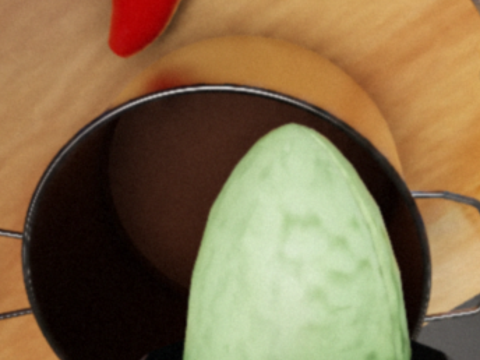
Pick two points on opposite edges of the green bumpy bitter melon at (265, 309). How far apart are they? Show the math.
Actual size ~ 3.9 cm
Edge pixels: (188, 306), (405, 317)
Size in pixels = sqrt((405 - 188)**2 + (317 - 306)**2) = 217 px
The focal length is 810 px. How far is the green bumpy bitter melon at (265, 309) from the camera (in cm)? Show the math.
Distance = focal length * actual size / size in pixels = 810 * 3.9 / 217 = 14.6 cm
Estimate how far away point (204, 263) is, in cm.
14.3
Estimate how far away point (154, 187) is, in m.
0.256
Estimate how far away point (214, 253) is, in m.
0.140
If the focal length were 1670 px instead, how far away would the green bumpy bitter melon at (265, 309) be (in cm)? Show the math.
Distance = focal length * actual size / size in pixels = 1670 * 3.9 / 217 = 30.0 cm
